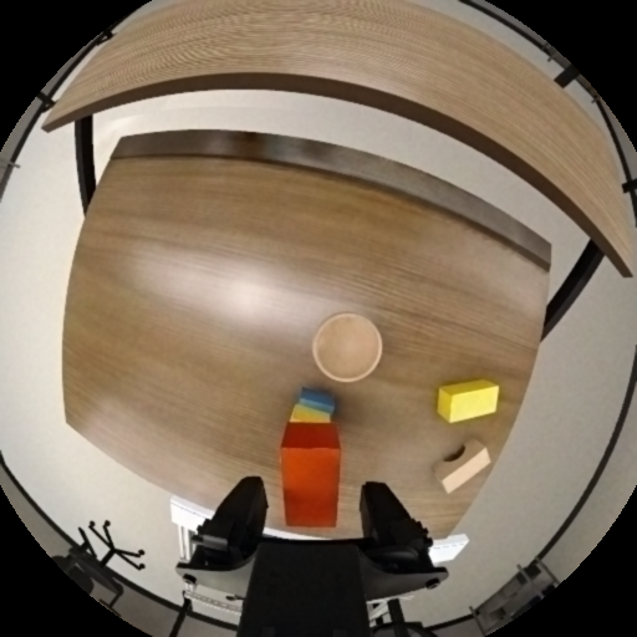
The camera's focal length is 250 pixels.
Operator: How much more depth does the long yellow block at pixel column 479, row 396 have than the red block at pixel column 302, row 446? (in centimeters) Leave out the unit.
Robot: 9.1
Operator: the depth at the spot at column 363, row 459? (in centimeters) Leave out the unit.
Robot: 22.8
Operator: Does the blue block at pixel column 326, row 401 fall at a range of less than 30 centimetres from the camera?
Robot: Yep
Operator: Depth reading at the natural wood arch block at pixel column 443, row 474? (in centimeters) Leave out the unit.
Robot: 20.8
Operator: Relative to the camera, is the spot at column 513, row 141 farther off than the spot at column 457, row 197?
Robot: Nope
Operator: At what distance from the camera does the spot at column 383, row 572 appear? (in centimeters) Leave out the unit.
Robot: 4.6
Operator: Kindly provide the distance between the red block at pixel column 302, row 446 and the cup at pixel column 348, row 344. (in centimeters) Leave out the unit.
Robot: 10.4
